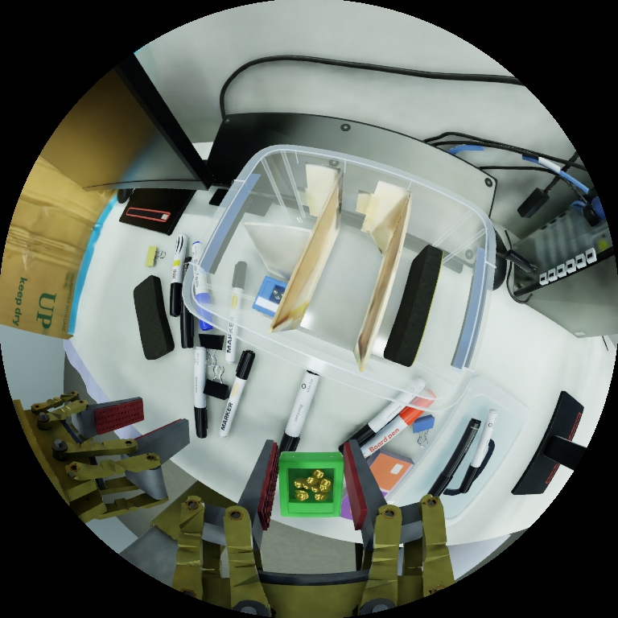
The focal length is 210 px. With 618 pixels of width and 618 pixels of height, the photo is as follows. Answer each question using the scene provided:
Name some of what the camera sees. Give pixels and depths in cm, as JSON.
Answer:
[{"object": "black cable", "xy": [224, 88], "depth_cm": 18.0}, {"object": "dividers", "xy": [306, 259], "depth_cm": 17.2}, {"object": "black eraser", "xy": [423, 291], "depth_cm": 18.9}, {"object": "green square box", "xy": [307, 481], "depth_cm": 10.8}]

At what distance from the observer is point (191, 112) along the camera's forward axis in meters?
0.243

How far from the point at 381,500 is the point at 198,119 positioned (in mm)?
563

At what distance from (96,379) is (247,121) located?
0.604 meters

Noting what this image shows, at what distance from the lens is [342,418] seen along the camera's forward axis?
0.238 m

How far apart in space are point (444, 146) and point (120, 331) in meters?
0.612

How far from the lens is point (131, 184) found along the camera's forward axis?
0.220m

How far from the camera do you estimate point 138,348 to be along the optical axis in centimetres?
28.8

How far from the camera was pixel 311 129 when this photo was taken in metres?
0.214

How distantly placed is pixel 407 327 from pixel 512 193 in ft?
0.882

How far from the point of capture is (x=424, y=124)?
0.167 m

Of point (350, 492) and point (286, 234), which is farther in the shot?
point (286, 234)

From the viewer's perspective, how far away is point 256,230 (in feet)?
0.619

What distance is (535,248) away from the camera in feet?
0.569

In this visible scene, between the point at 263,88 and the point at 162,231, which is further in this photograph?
the point at 162,231

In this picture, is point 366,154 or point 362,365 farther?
point 366,154

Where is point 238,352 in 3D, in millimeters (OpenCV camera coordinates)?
(-92, 57, 265)

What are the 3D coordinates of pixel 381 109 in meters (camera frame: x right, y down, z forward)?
(0.090, -0.250, 0.175)
